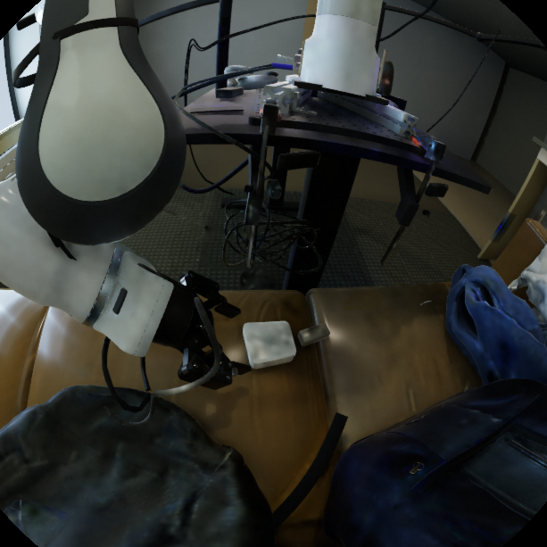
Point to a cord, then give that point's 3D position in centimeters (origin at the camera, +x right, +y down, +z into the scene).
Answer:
(220, 76), at (-9.5, -36.0, 34.2)

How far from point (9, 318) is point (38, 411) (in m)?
0.357

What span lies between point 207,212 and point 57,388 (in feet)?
3.944

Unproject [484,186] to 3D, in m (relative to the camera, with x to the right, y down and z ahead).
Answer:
(0.384, -0.159, 0.313)

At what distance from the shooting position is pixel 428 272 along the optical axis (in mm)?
1203

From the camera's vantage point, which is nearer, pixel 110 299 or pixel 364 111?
pixel 110 299

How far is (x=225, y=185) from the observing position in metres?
1.581

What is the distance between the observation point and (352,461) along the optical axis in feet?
0.804

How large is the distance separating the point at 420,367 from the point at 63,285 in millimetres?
510

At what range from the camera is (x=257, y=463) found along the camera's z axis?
10.63 inches

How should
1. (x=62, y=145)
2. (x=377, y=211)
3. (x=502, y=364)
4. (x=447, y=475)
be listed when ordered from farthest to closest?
(x=377, y=211) > (x=502, y=364) > (x=447, y=475) > (x=62, y=145)

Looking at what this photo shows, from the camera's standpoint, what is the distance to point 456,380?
34.8 centimetres

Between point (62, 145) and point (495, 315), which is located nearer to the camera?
point (62, 145)

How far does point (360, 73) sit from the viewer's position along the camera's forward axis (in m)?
0.295

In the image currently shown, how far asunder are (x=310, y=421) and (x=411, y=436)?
0.523 feet

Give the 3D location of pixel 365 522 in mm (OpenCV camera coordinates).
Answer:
(87, 231, 133)

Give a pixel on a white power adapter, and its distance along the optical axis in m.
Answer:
(276, 335), 0.380 m

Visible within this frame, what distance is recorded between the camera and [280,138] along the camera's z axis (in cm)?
28.0

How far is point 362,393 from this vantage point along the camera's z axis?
14.10 inches
